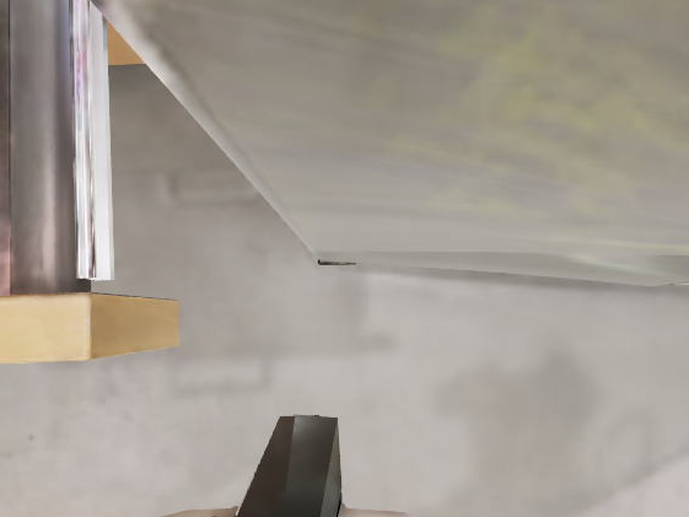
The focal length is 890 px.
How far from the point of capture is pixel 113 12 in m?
0.210

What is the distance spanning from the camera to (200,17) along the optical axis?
0.207 meters

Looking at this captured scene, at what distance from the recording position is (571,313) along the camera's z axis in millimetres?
1056

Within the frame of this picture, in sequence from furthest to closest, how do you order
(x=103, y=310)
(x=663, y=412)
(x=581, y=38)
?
(x=663, y=412) → (x=103, y=310) → (x=581, y=38)

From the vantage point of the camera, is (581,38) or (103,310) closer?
(581,38)

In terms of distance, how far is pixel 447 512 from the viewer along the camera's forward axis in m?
1.044

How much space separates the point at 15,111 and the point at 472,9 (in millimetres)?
166

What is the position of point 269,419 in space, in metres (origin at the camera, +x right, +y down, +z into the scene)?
(-0.088, 0.189, 1.057)

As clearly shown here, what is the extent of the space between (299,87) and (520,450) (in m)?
0.860

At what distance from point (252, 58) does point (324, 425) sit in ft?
0.435

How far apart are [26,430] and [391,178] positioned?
0.795 m

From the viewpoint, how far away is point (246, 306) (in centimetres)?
106.7

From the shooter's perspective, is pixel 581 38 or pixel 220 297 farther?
pixel 220 297

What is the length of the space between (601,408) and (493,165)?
0.757 meters

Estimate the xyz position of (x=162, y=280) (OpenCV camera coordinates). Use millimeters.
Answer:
(-215, 26, 1071)

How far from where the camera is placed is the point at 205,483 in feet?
3.458

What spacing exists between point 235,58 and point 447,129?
0.306ft

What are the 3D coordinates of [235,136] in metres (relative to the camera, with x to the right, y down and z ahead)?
(-0.041, -0.046, 0.341)

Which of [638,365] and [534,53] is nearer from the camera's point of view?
[534,53]

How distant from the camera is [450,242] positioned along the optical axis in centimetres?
69.6

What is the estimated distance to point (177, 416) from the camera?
106.0 centimetres

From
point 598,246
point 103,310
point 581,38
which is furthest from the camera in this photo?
point 598,246

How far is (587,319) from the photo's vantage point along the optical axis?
1055mm
